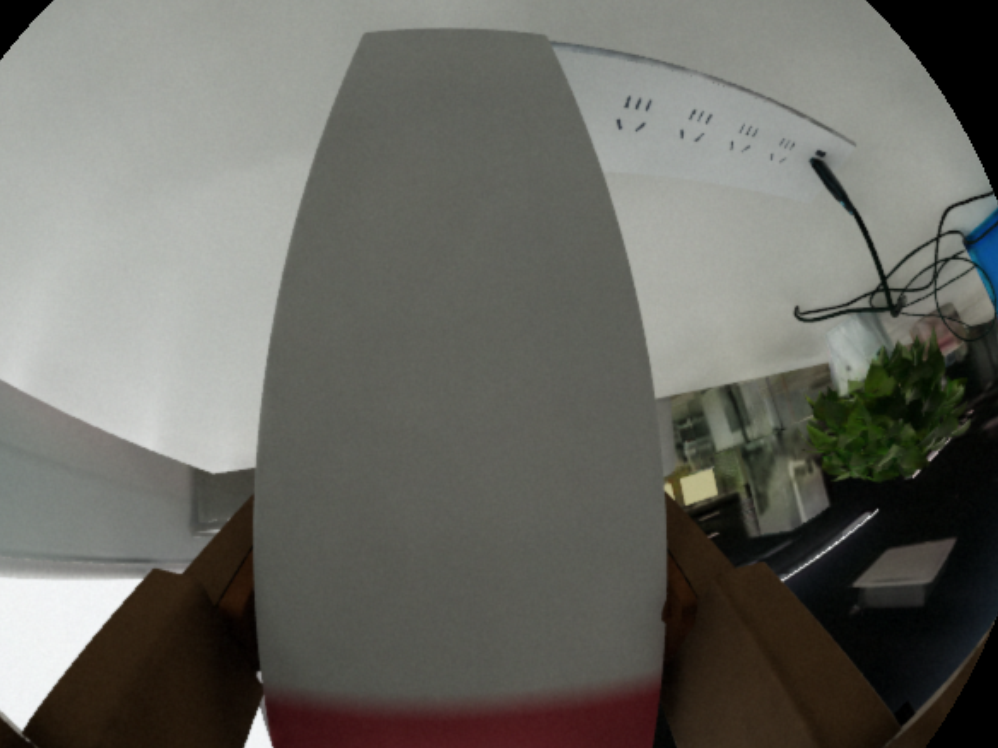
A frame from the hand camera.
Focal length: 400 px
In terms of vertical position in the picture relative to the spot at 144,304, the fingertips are further down.
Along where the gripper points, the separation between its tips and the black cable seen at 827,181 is 5.4 in.
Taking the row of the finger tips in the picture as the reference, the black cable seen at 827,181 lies above it.
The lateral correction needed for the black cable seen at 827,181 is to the right.
